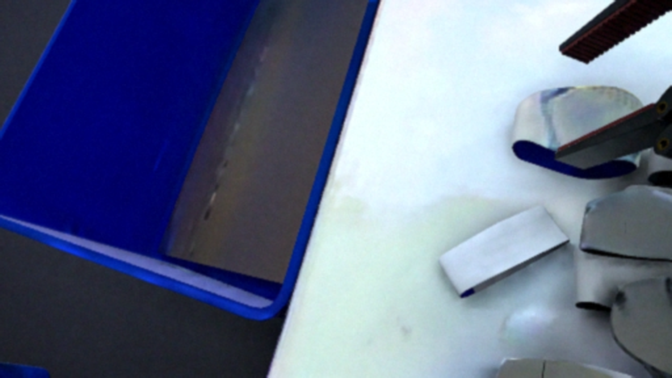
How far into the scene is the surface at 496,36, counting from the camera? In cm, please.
Approx. 43.9 cm

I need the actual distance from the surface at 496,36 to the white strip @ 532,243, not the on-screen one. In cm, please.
Approx. 18.8 cm

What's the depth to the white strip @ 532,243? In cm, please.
Approx. 35.4 cm

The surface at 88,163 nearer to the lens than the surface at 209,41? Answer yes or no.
Yes

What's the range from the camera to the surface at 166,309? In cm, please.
Approx. 136.3 cm

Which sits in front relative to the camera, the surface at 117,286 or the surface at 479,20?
The surface at 479,20

